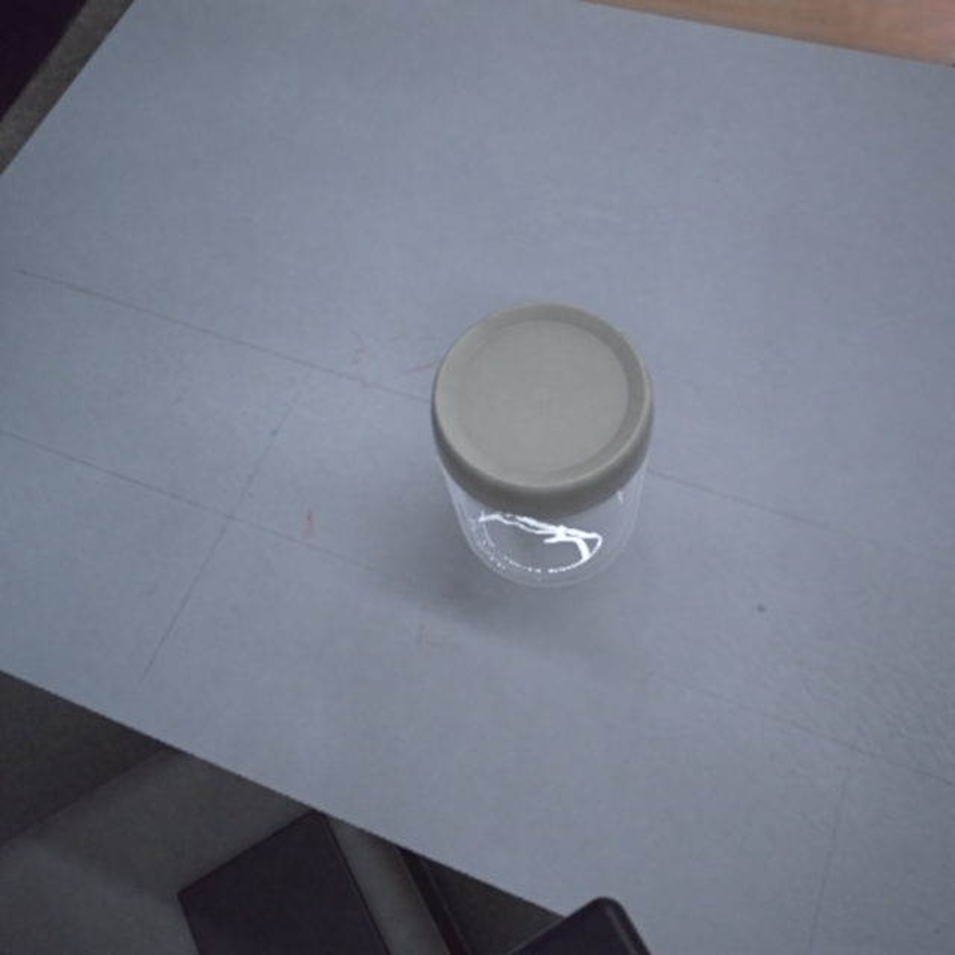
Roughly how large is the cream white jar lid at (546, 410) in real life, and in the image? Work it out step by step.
Real size ≈ 7.9 cm
Edges: (431, 410), (653, 410)
Size in the image = 653 − 431 = 222 px
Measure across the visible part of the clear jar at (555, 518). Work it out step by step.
Real size ≈ 7.3 cm
Edges: (461, 524), (636, 514)
Size in the image = √((636 − 461)² + (524 − 514)²) = 175 px
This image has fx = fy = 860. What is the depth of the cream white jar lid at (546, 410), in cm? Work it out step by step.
Depth = focal length × real size / size in the image = 860 × 7.9 / 222 = 30.6 cm
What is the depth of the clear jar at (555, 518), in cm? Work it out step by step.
Depth = focal length × real size / size in the image = 860 × 7.3 / 175 = 35.9 cm
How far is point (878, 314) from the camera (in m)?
0.435
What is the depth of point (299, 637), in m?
0.394
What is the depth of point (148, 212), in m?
0.512
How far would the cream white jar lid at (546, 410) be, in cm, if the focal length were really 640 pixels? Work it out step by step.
Depth = focal length × real size / size in the image = 640 × 7.9 / 222 = 22.8 cm
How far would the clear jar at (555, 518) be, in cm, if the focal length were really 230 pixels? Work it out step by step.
Depth = focal length × real size / size in the image = 230 × 7.3 / 175 = 9.6 cm
